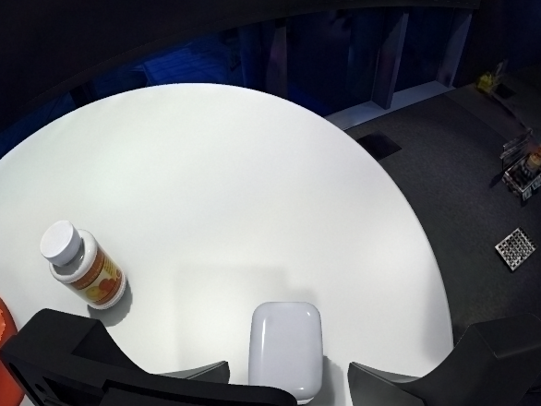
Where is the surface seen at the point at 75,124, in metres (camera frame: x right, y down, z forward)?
(-0.413, -0.169, 0.521)

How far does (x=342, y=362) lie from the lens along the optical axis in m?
0.223

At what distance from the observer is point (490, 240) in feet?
4.621

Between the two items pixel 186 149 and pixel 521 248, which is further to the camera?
pixel 521 248

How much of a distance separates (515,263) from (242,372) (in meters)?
1.769

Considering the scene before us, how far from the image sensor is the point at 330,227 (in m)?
0.316

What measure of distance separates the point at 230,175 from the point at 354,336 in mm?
242

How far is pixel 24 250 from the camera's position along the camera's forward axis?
1.045ft

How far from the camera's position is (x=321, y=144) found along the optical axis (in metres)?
0.408

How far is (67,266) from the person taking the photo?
8.41 inches

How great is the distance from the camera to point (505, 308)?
3.750 feet

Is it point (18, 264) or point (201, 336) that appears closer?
point (201, 336)

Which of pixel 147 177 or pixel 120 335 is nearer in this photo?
pixel 120 335

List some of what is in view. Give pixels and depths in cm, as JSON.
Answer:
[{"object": "lattice plate", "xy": [522, 243], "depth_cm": 133.3}]

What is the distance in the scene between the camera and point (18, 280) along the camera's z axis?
0.944 ft

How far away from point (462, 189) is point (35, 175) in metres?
2.085

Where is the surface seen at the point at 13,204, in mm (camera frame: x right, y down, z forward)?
(-448, -3, 382)

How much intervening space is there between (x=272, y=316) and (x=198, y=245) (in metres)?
0.170
